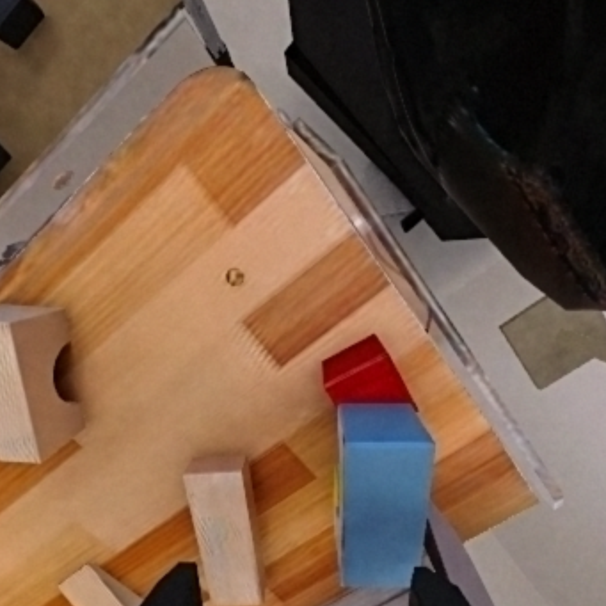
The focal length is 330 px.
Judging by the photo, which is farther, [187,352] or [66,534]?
[66,534]

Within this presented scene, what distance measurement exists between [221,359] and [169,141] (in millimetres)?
91

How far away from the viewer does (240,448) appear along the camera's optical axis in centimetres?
16.3

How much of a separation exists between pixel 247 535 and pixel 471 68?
0.311 meters

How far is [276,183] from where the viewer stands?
143mm

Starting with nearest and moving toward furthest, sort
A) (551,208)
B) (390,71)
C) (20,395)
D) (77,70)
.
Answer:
1. (20,395)
2. (551,208)
3. (390,71)
4. (77,70)

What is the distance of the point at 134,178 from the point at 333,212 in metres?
0.081

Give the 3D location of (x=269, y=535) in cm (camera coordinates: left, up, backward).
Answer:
(1.9, -13.4, -17.1)

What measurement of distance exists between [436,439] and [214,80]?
0.183 meters

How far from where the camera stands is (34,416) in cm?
13.4

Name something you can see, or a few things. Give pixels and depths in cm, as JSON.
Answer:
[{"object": "blue arch", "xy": [390, 512], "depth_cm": 10.0}, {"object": "red block", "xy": [365, 374], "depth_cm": 12.3}, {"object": "plain wood block", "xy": [231, 576], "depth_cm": 15.9}, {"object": "wooden arch", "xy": [22, 420], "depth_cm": 13.2}]

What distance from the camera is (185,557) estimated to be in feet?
0.577

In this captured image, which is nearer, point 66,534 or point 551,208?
point 66,534

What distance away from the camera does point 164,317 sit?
154mm

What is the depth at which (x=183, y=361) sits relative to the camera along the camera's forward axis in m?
0.157

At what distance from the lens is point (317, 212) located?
144 millimetres

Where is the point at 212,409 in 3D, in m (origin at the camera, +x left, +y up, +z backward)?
(0.045, -0.055, -0.160)

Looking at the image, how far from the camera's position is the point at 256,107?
0.458ft
